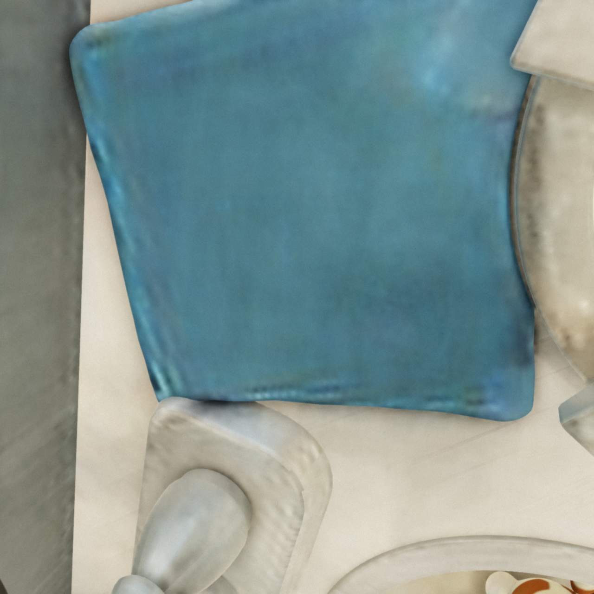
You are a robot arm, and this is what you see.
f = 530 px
**Question:** need distance the point at (352, 475) to the tap handle near (184, 556)
In centimeters, please. Leave out the unit.
**Answer:** 5.2

**Question:** Of the point at (45, 294) and the tap handle near (184, 556), which sits deeper in the scene?
**Answer:** point at (45, 294)

**Question:** From where this photo was taken, how far away is the point at (494, 338), in centimeters? Leave out the unit.
**Answer:** 12.0

**Question:** From the camera, how far is the point at (458, 53), in centimeters? Leave out the unit.
**Answer:** 10.2

**Question:** What's the depth to the point at (352, 475), in centimeters? Leave out the unit.
**Answer:** 15.9

**Question:** distance from camera to the point at (96, 3), in centimeters? Leave out the unit.
**Answer:** 13.5

**Question:** What's the depth of the point at (226, 292) in this frame, in centimeters? Leave out the unit.
**Answer:** 14.2

**Question:** is the point at (469, 506) further away than 20 cm from cam
(Y/N)
**Answer:** N

